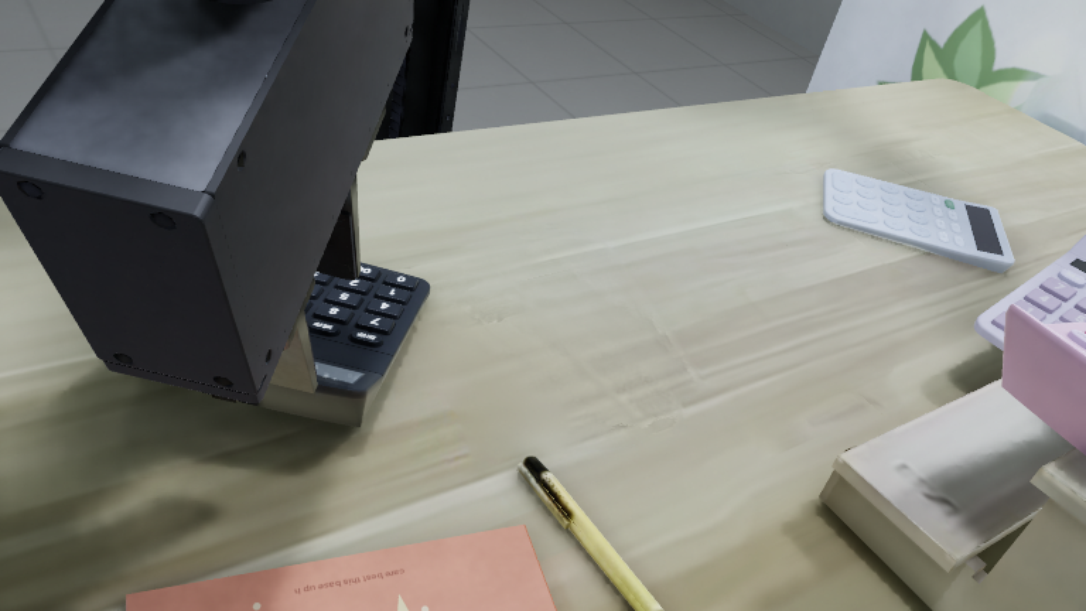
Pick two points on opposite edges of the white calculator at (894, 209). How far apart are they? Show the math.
True size: about 14.2 cm
Endpoints: (823, 188), (1009, 244)
Size in the image = sqrt((1009 - 823)^2 + (244 - 188)^2) = 194 px
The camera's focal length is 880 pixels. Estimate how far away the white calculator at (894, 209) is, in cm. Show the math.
Distance = focal length * true size / size in the image = 880 * 14.2 / 194 = 64.4 cm
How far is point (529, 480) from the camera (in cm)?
39.7
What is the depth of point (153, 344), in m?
0.219
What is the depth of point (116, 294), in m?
0.201
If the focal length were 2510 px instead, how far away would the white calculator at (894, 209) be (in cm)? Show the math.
Distance = focal length * true size / size in the image = 2510 * 14.2 / 194 = 183.7 cm
